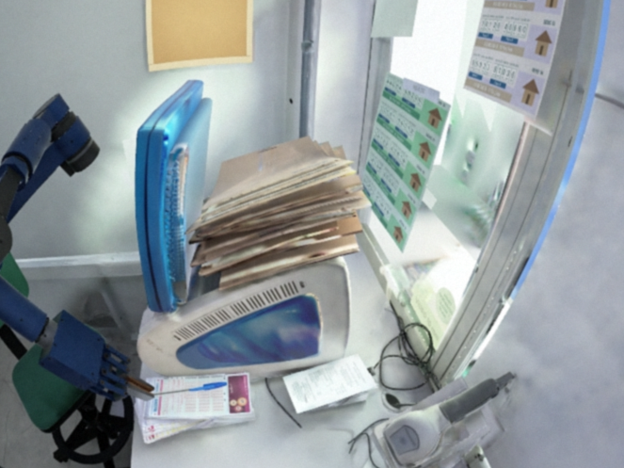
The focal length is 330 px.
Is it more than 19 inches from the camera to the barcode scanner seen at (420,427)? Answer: No
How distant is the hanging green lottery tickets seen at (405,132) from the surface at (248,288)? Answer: 17.7 inches
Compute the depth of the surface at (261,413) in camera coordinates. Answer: 21.9 inches
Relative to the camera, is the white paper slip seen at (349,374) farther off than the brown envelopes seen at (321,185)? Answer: Yes
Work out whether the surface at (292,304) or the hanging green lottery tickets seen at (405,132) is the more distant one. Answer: The hanging green lottery tickets seen at (405,132)
